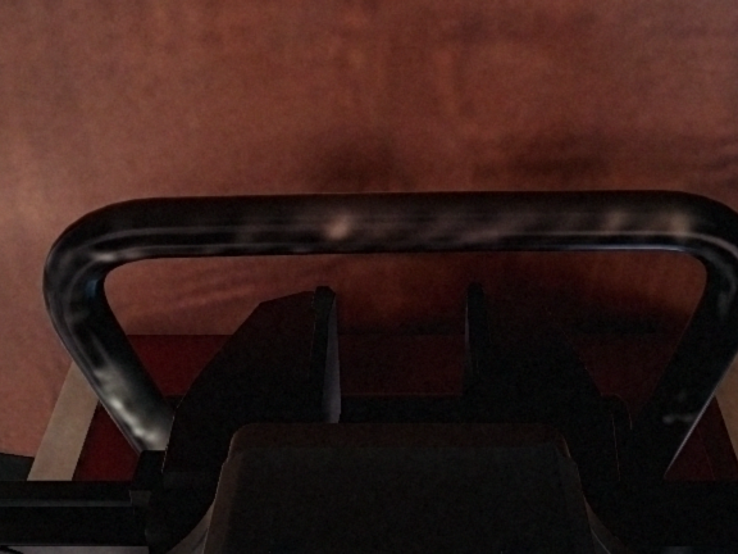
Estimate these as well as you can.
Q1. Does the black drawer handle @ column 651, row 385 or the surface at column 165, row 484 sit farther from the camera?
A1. The black drawer handle @ column 651, row 385

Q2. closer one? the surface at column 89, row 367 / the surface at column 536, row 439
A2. The surface at column 536, row 439

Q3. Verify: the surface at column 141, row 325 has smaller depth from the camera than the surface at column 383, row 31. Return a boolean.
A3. False

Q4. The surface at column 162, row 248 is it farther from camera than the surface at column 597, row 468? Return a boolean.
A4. True

